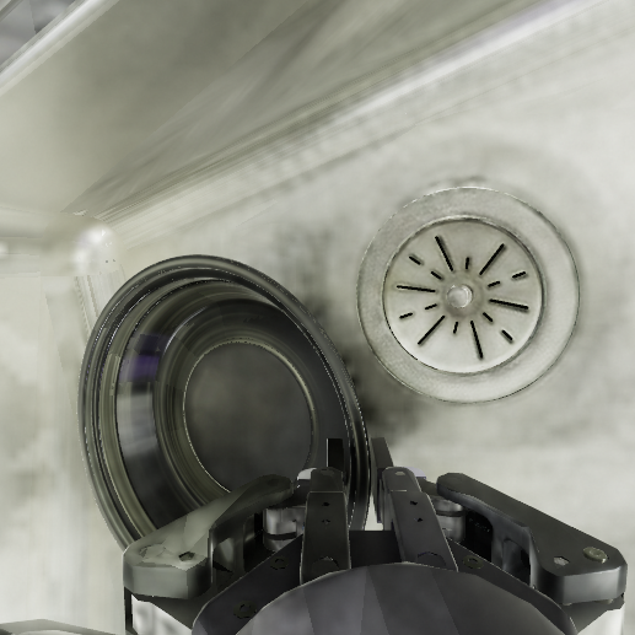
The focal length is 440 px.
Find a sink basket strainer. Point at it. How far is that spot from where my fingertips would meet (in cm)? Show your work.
Where the fingertips would meet: pixel (357, 462), depth ≈ 20.3 cm
Sink basket strainer: pixel (469, 272), depth ≈ 25.0 cm
Forward = object depth - fingertip depth = 25.0 - 20.3 = 4.7 cm
Right of the fingertips ≈ 6.7 cm
Down from the fingertips ≈ -9.3 cm
Straight-line distance = √(forward² + right² + down²) = √(4.7² + 6.7² + (-9.3)²) = 12.4 cm
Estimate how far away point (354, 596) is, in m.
0.07
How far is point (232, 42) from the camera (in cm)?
17.1
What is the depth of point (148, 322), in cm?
25.5
